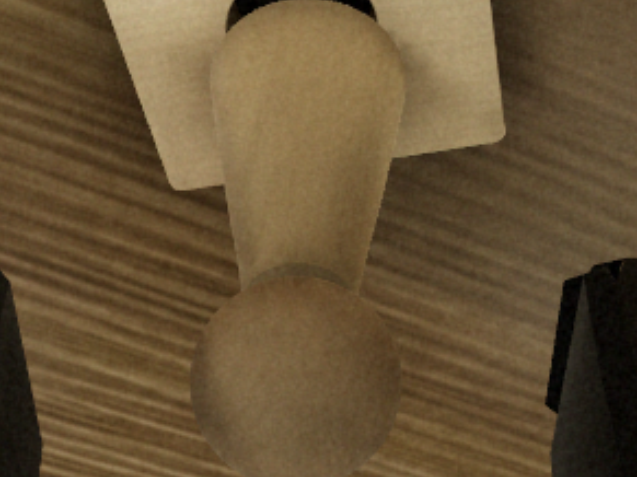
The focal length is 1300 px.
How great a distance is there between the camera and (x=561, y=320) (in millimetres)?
125

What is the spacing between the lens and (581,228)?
0.191 meters

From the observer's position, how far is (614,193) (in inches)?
7.36

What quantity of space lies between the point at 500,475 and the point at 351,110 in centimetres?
10.6

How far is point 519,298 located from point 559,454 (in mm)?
76

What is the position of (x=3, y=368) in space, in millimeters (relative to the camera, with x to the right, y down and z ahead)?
(-28, 11, 113)

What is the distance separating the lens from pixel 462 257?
0.196 metres

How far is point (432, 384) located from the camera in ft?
0.703

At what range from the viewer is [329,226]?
0.133 meters

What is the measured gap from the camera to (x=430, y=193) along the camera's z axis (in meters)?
0.188

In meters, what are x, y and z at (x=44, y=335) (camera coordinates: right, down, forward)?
(-0.044, 0.016, 0.208)

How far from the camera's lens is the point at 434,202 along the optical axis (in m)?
0.189

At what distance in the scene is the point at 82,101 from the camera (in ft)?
0.584

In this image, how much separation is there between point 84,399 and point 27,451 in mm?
96

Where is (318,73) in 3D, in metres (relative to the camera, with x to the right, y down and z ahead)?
(0.000, -0.018, 0.146)
